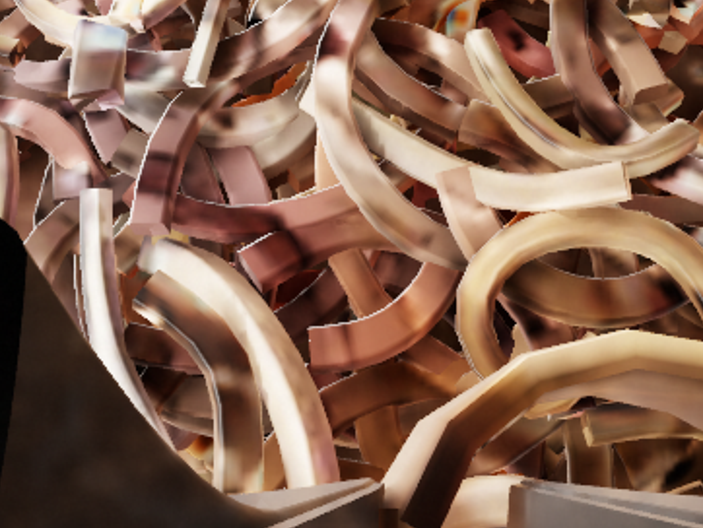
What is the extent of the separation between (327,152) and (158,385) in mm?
69

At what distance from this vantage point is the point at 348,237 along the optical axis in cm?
21.9

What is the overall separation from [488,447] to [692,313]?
0.062 meters

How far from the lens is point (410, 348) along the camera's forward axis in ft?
0.726

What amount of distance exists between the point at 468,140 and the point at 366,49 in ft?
0.116

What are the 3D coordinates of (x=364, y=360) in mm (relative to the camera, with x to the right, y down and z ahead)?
(3, 21, 206)

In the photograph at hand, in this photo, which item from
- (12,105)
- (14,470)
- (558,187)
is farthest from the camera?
(12,105)

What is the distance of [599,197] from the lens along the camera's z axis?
0.645ft

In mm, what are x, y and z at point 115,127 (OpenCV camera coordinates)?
(-64, -38, 251)

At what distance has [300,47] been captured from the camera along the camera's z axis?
0.239 metres

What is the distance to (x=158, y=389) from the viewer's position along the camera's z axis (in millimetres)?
225

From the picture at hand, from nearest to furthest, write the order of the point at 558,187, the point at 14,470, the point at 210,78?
the point at 14,470, the point at 558,187, the point at 210,78

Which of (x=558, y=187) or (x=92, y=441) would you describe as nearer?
(x=92, y=441)

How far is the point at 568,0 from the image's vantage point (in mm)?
231

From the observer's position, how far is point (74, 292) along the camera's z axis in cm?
23.9

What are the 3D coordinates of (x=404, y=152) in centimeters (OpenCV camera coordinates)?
(1.3, -2.7, 21.7)

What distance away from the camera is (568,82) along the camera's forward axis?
227 millimetres

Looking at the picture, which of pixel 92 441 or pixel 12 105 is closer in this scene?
pixel 92 441

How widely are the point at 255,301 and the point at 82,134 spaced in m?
0.079

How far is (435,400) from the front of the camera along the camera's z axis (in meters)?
0.222

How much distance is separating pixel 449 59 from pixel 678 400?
0.492ft

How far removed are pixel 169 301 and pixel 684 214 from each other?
133 mm

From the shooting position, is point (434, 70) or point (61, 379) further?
point (434, 70)
